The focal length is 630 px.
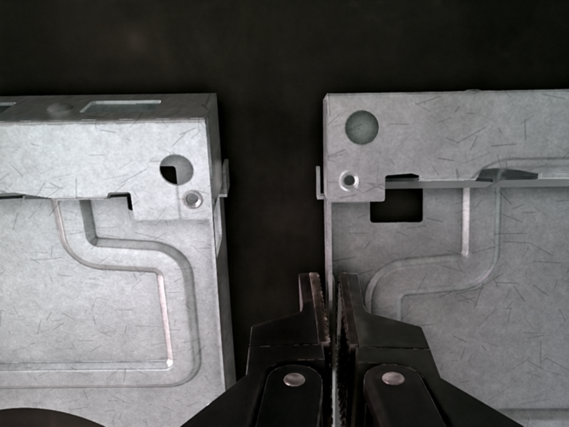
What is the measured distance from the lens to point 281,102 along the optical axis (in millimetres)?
165

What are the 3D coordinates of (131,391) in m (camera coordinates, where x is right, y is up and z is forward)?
(-0.048, -0.056, 0.199)

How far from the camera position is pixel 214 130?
0.15 m

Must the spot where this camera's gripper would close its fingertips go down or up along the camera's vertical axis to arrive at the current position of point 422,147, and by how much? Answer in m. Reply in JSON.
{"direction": "up", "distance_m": 0.039}

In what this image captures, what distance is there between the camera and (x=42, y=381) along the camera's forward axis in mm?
195

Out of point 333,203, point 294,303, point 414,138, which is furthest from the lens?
point 294,303

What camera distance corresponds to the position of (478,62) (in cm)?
16.2

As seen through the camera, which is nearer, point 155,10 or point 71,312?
point 155,10

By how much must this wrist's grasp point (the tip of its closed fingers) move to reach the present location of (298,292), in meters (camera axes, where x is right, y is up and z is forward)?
(-0.007, 0.001, 0.019)

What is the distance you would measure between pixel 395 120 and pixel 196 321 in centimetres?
8.7

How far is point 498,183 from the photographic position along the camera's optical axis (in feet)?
0.48

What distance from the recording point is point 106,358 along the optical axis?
19.3cm

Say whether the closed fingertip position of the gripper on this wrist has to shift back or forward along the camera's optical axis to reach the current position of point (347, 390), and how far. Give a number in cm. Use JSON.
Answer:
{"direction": "back", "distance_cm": 3.6}

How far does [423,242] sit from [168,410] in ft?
0.33

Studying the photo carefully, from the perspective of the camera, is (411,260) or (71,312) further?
(71,312)

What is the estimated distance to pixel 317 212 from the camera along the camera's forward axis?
0.567 ft

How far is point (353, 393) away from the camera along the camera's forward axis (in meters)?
0.13

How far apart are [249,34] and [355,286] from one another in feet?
0.23

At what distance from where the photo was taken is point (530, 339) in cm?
16.8

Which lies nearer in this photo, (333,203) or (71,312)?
(333,203)

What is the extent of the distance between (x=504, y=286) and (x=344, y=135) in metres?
0.06

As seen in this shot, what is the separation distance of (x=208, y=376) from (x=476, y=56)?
12.2 cm

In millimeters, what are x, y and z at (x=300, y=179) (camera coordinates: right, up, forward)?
(4, 9, 169)

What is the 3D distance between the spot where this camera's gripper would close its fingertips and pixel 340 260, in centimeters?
1.2

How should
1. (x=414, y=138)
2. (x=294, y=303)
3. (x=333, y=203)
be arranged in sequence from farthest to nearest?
1. (x=294, y=303)
2. (x=333, y=203)
3. (x=414, y=138)

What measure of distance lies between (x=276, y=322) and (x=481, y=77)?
83mm

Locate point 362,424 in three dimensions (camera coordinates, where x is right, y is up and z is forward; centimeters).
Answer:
(1.6, -4.2, 12.5)
